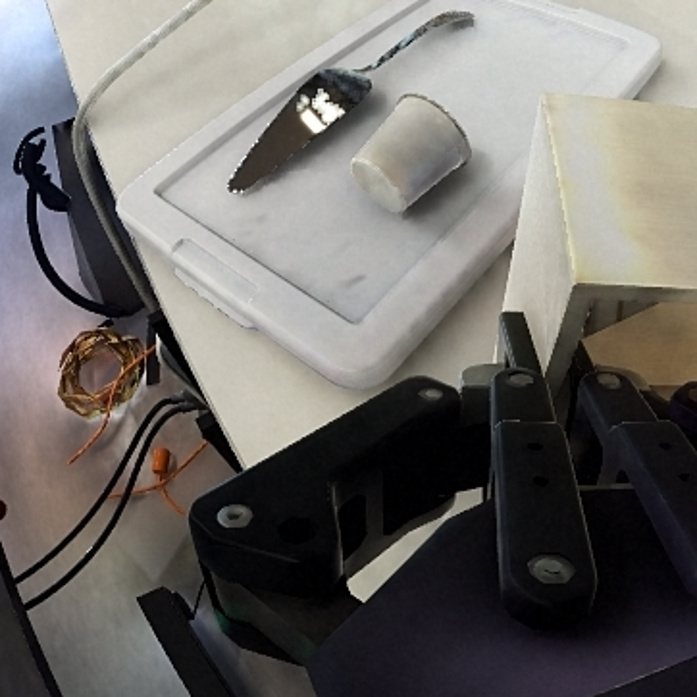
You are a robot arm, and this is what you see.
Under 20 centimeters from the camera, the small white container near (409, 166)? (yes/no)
No.
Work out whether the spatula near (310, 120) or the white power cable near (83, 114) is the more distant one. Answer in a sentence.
Between the spatula near (310, 120) and the white power cable near (83, 114), the object deeper in the scene is the white power cable.
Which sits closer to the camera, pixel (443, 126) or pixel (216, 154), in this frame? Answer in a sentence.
Of pixel (443, 126) and pixel (216, 154), nearest the camera position is pixel (443, 126).
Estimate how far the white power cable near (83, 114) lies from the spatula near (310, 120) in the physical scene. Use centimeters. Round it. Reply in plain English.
Straight-line distance, the spatula near (310, 120) to the white power cable near (83, 114): 19 centimeters.
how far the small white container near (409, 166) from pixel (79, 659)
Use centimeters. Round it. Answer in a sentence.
The distance of the small white container near (409, 166) from pixel (79, 659) is about 115 centimeters.
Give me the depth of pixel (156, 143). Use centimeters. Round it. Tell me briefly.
In camera coordinates, pixel (156, 143) has a depth of 40 centimeters.
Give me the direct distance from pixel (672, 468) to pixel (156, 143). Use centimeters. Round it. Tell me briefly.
The Euclidean distance from pixel (672, 468) to pixel (156, 143) measures 39 centimeters.
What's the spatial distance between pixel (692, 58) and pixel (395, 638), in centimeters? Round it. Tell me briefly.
Between pixel (692, 58) and pixel (395, 638), the distance is 46 centimeters.
